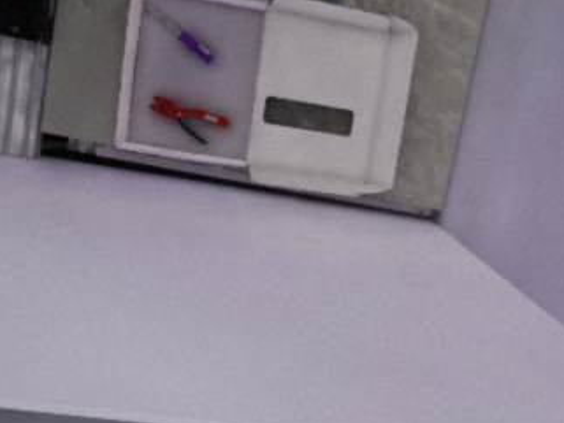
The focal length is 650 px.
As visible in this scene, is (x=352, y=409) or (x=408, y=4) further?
(x=408, y=4)

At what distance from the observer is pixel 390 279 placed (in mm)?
697

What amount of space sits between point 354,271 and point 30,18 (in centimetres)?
73.1

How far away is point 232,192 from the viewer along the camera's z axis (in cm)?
117.7

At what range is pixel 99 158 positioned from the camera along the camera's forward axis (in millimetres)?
1936

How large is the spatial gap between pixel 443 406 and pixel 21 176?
2.550 feet

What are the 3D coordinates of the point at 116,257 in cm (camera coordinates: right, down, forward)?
(-14.9, 4.2, 62.7)

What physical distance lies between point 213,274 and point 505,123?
0.51 m

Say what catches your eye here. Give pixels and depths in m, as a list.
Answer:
- white box (341, 114): 1.114 m

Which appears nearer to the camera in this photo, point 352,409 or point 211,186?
point 352,409

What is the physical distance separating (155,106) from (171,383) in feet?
2.70

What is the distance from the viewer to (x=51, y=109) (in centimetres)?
116.4

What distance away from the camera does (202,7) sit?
113.3 centimetres

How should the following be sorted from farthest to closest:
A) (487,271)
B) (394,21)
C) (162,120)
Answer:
(162,120) > (394,21) > (487,271)

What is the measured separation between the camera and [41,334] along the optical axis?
423 millimetres

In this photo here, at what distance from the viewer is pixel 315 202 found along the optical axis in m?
1.22

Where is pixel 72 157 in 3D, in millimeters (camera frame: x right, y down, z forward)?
(-577, -152, 1937)

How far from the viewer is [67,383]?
0.36 metres
